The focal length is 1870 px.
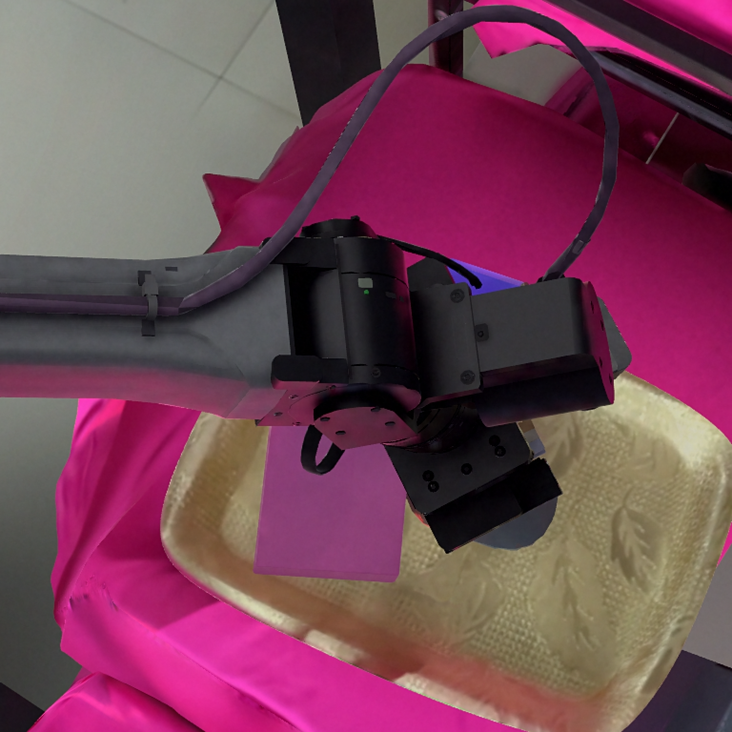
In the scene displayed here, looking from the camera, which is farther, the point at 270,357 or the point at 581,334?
the point at 581,334

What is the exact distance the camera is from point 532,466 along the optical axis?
953mm

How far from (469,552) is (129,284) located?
409 mm

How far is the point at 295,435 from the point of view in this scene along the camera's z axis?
3.600 feet

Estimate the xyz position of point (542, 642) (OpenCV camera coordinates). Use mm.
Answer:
(101, 158, 1070)

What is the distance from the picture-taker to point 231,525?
1.114 metres

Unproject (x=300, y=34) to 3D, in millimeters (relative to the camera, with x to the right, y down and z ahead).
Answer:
(-54, -272, 1539)

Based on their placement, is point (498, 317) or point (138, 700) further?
point (138, 700)

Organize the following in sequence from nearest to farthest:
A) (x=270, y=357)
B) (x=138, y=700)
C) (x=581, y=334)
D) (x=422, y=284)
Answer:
(x=270, y=357) → (x=581, y=334) → (x=422, y=284) → (x=138, y=700)

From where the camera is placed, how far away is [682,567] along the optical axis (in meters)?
1.059

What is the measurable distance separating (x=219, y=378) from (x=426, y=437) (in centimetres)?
15.1

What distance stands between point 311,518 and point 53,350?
378mm

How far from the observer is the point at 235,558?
43.38 inches

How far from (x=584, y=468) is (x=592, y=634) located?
99 mm

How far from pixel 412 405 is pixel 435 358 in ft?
0.105

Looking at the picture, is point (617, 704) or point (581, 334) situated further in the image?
point (617, 704)

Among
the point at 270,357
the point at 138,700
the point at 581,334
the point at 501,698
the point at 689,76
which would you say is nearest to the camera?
the point at 270,357

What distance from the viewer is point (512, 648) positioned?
107.1 cm

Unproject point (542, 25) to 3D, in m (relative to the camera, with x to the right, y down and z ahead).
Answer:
(0.075, -0.145, 0.796)

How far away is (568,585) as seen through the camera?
108.0 centimetres

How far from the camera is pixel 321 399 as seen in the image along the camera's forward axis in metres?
0.774

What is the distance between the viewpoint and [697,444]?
1.077 m
